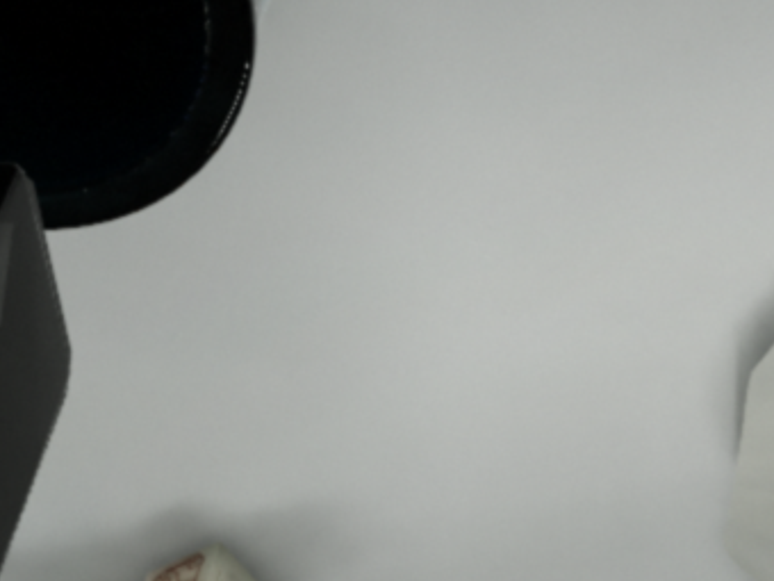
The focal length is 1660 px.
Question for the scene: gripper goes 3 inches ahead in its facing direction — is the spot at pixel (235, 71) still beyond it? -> yep
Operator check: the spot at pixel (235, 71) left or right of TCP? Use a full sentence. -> The spot at pixel (235, 71) is positioned to the gripper's left.
